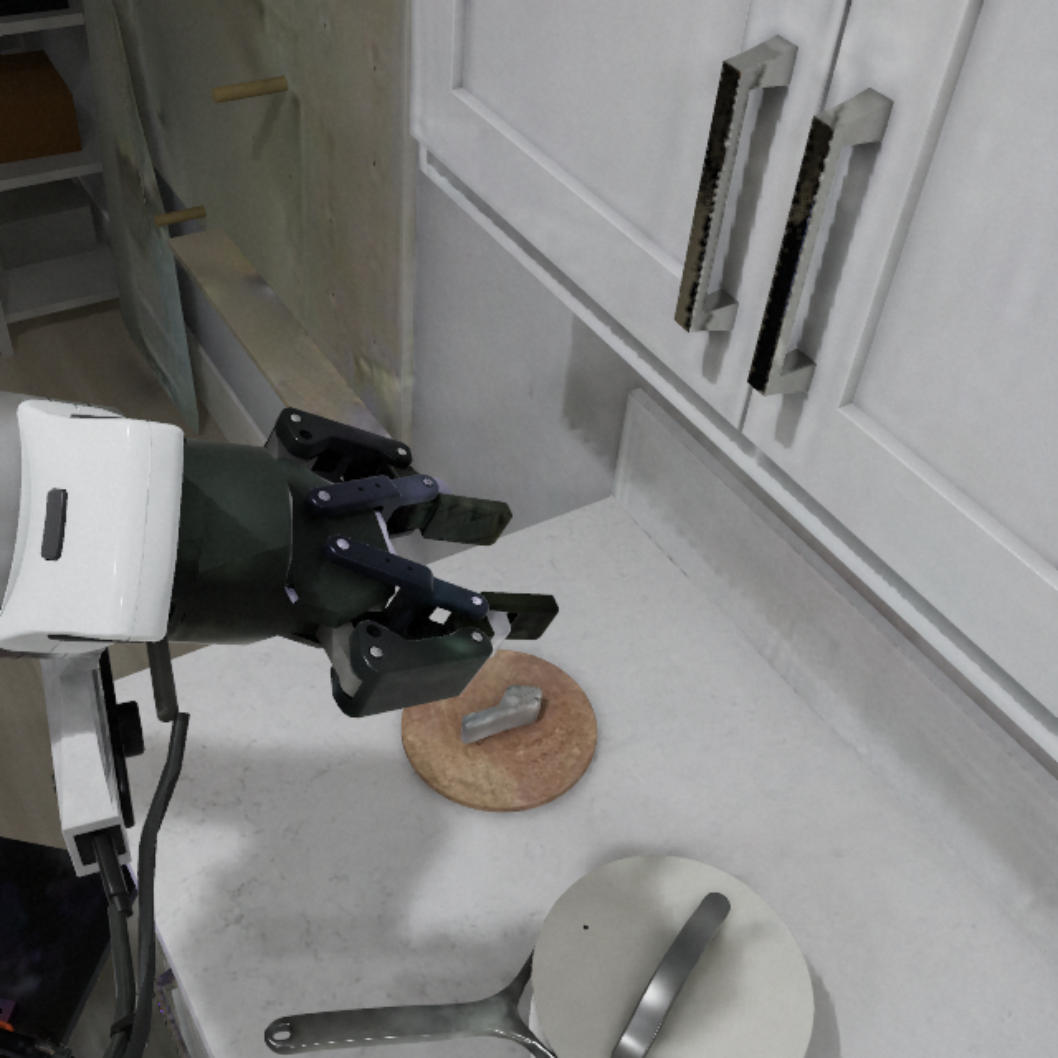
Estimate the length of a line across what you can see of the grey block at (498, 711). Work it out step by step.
True size ≈ 7.9 cm
Opposite edges: (461, 723), (540, 698)
Apparent size = √((540 - 461)² + (723 - 698)²) = 83 px
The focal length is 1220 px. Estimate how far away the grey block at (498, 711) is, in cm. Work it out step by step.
Distance from the camera = focal length · true size / apparent size = 1220 · 7.9 / 83 = 116.1 cm
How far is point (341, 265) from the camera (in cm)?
190.6
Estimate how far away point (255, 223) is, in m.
2.20
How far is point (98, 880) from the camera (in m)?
1.20
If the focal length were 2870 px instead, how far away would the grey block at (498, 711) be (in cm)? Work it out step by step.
Distance from the camera = focal length · true size / apparent size = 2870 · 7.9 / 83 = 273.2 cm
